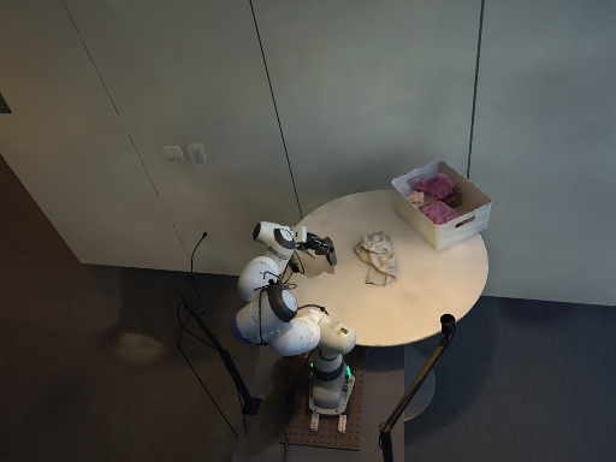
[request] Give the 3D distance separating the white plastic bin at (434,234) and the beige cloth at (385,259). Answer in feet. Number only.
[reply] 0.8
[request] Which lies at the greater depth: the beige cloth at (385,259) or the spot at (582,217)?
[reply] spot at (582,217)
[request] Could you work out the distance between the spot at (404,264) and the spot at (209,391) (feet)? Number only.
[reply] 5.4
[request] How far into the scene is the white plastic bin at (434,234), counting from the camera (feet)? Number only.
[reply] 6.5
